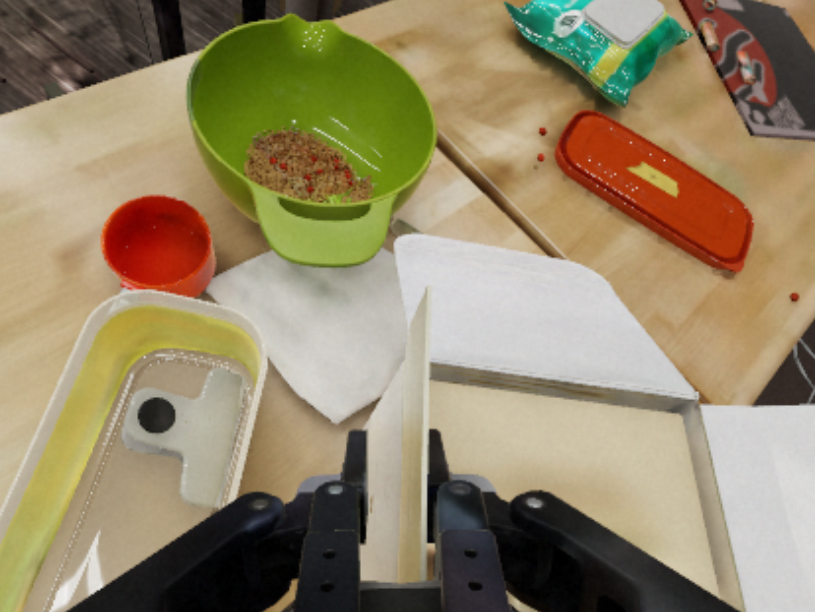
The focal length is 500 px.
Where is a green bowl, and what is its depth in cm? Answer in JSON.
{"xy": [290, 52], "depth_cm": 41.8}
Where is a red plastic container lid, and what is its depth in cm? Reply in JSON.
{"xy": [711, 231], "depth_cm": 53.8}
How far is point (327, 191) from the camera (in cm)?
43.3
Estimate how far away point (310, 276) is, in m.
0.410
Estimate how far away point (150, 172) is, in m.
0.417
